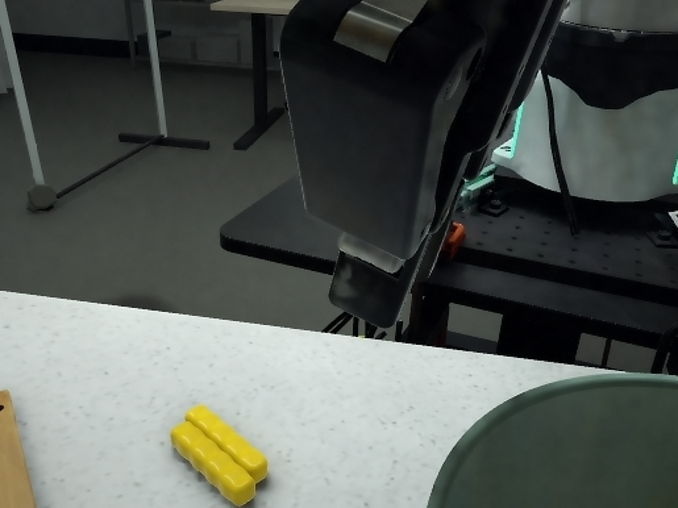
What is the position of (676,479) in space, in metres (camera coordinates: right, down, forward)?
(0.118, 0.079, 0.225)

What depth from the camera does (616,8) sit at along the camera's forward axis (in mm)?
516

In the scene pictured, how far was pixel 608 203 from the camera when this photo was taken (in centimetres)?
58.9

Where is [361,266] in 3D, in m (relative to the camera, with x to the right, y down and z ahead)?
(0.006, 0.004, 0.181)

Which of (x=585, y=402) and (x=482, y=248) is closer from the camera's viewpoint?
(x=585, y=402)

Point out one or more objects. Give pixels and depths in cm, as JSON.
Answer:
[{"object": "spatula", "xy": [5, 473], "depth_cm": 27.8}]

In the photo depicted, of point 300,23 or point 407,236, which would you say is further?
point 407,236

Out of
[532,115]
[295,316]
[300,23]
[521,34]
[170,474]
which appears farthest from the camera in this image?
[295,316]

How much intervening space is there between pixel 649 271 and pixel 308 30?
0.489m

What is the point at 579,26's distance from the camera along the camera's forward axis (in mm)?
537

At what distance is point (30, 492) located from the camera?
0.885 feet

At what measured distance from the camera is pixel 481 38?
105mm

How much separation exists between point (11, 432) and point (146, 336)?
0.099 meters

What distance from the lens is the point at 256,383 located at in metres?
0.349

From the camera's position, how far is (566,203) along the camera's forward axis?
0.558 meters

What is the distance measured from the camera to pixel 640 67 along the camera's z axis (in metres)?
0.524

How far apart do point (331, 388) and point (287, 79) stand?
0.851ft
